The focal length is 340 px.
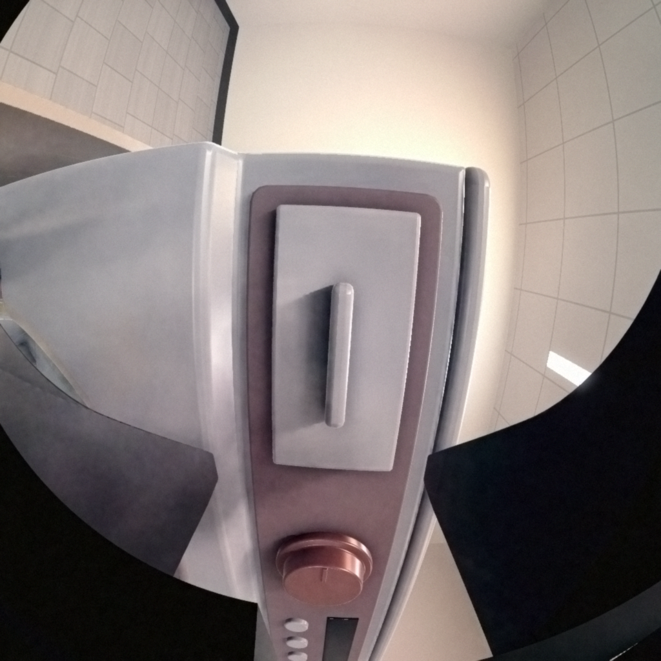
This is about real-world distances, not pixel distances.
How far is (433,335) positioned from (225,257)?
0.081 meters

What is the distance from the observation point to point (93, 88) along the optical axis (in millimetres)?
1097

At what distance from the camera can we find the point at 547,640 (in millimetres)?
16

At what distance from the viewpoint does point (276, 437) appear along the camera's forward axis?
5.02 inches

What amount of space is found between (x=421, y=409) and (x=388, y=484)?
0.122 ft

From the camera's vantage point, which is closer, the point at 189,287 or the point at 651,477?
the point at 651,477

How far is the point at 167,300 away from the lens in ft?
0.350

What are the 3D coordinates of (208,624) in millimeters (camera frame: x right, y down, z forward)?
(-7, 17, 13)

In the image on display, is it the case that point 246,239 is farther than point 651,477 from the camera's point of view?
Yes

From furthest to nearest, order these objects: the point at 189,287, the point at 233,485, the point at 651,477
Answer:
the point at 233,485 > the point at 189,287 > the point at 651,477

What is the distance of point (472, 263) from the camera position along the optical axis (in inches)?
4.51

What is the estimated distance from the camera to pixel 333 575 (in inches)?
5.03

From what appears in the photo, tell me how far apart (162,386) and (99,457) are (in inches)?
2.73

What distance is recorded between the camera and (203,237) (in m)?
0.103

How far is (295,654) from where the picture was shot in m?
0.176

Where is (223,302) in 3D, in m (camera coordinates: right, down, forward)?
(-0.038, -0.010, 0.118)

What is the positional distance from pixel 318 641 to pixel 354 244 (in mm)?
261
